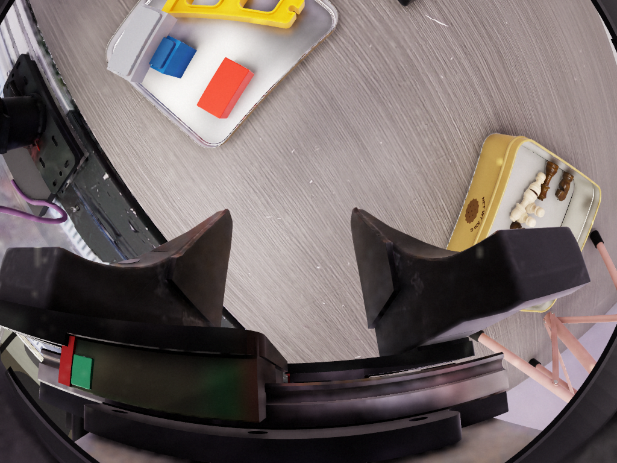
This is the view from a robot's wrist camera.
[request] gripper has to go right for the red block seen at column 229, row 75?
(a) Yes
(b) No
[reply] b
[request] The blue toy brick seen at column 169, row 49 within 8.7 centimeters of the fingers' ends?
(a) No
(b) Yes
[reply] a
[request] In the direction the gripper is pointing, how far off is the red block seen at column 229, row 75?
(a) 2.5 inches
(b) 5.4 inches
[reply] b
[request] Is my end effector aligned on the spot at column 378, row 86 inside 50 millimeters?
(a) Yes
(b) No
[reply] b
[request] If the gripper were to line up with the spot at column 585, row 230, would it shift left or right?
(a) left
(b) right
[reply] b
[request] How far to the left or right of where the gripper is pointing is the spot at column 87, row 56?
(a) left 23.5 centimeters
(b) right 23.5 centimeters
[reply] a
